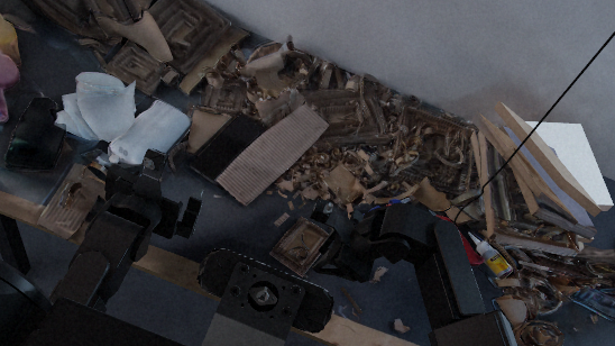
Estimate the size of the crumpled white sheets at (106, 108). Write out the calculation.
Actual span ≈ 12.9 cm
Edge pixels: (61, 97), (134, 116)
Apparent span = √((134 - 61)² + (116 - 97)²) = 75 px
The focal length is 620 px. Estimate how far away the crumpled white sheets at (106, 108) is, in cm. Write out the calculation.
Distance = focal length × actual span / apparent span = 620 × 12.9 / 75 = 106.6 cm
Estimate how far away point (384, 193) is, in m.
1.199
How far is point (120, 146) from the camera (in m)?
1.076
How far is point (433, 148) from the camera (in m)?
1.291
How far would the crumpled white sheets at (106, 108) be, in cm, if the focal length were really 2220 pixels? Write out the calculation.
Distance = focal length × actual span / apparent span = 2220 × 12.9 / 75 = 381.8 cm
